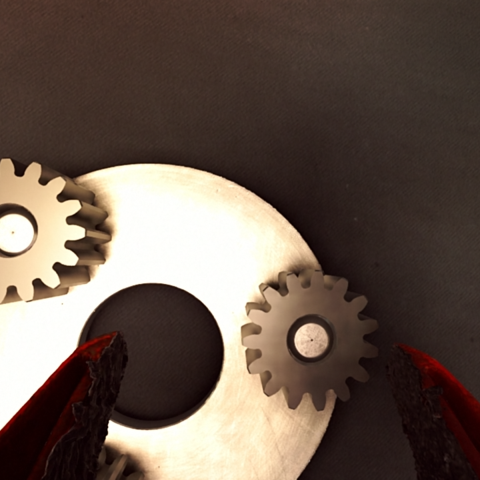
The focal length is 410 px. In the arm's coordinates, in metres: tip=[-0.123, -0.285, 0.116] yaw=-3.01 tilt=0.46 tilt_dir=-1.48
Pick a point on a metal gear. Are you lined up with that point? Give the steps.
Metal gear: at (67, 243)
Going straight down, the gripper lands at: (257, 344)
Error right in the picture ~ -0.057 m
Error up in the picture ~ 0.029 m
Picture right, in the arm's axes = (cos(yaw), sin(yaw)) = (cos(-3.01), sin(-3.01)) = (-0.991, -0.131)
Picture up, in the arm's axes = (-sin(yaw), cos(yaw)) = (0.131, -0.991)
Move = error right * picture right + error up * picture up = -0.057 * (-0.991, -0.131) + 0.029 * (0.131, -0.991) = (0.060, -0.021) m
New position = tip + move = (-0.123, -0.285) + (0.060, -0.021) = (-0.063, -0.306) m
Length of the move = sqrt(0.060**2 + (-0.021)**2) = 0.064 m
Lined up (within 0.02 m)? 0.064 >= 0.02, so no
